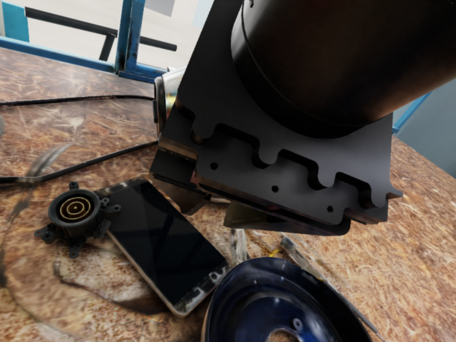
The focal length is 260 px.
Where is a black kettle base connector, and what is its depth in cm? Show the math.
Location: (70, 222)
Edges: (50, 204), (102, 237)
Size in pixels = √((102 - 50)² + (237 - 204)²) = 62 px
Actual size ≈ 4.8 cm
Depth = focal length × actual size / size in pixels = 260 × 4.8 / 62 = 20.1 cm
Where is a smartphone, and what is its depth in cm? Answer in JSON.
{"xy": [149, 246], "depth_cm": 22.9}
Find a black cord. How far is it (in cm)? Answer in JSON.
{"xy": [36, 179], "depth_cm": 24.1}
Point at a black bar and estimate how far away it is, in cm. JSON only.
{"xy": [69, 22], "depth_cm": 78.9}
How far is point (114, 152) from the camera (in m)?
0.310
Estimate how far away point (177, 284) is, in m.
0.212
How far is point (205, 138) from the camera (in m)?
0.069
